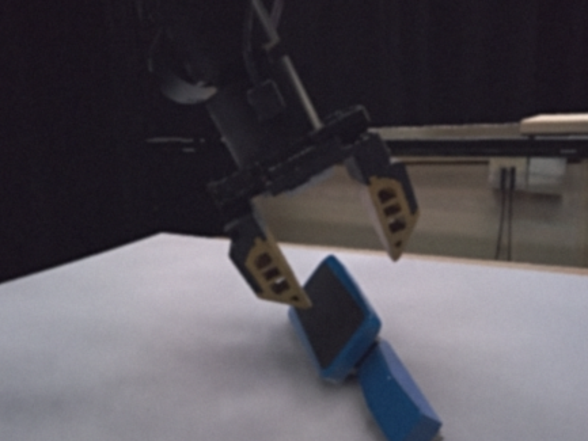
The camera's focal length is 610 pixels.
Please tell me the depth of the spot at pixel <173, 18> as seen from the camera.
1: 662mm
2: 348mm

2

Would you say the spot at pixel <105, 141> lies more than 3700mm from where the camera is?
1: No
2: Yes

1

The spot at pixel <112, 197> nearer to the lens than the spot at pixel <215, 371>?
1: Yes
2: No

2

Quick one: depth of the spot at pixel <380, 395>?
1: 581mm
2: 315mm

2

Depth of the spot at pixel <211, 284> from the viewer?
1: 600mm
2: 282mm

1

